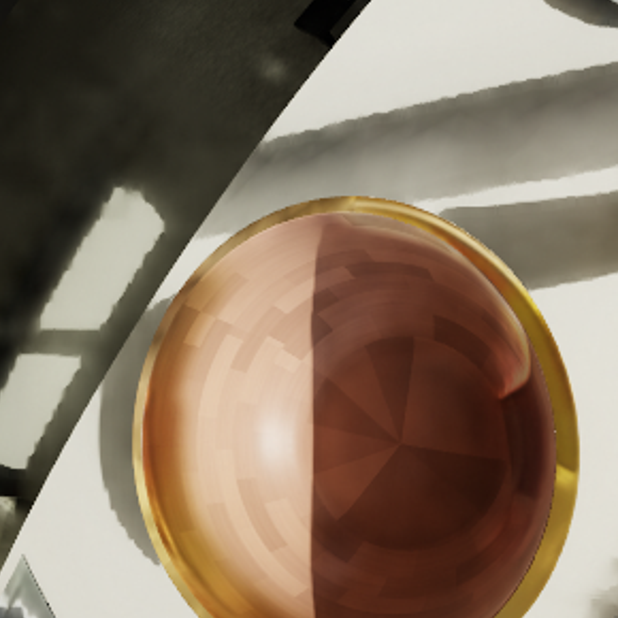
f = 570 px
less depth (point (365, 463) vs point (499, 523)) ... point (499, 523)
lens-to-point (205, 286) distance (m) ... 0.400
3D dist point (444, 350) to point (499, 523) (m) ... 0.136
